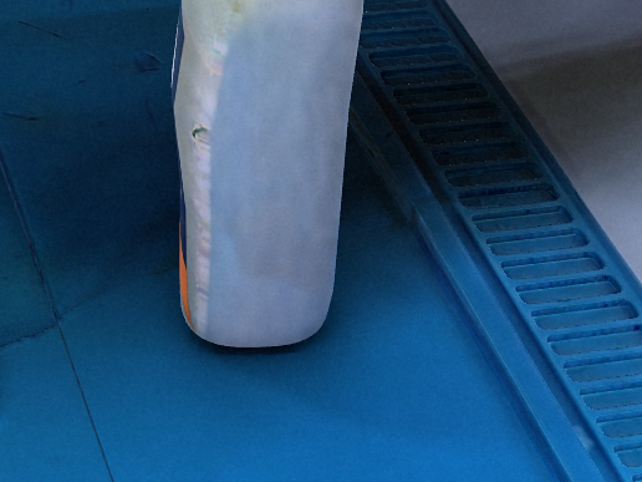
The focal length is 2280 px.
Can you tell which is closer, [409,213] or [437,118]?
[409,213]

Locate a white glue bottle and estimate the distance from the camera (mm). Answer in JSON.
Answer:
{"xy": [274, 202], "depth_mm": 321}

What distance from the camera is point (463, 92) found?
405 millimetres

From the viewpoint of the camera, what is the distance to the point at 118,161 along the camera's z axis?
37.8 cm

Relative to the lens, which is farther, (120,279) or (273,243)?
(120,279)

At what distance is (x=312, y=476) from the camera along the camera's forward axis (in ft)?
1.04

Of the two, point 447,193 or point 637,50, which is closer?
point 447,193

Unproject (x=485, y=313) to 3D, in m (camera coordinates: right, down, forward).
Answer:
(0.025, 0.011, 0.346)

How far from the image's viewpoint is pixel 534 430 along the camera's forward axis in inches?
12.88

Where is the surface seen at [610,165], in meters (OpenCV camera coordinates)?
(0.050, -0.013, 0.394)

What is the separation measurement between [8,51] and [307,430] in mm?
113

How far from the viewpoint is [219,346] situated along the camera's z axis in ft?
1.11

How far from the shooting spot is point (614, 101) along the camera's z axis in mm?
411

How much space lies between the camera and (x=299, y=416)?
0.33 metres

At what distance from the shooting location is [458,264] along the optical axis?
356 mm

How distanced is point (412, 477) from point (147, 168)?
84 mm

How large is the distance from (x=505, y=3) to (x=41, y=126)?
102 millimetres

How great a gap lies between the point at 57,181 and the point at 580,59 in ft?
0.35
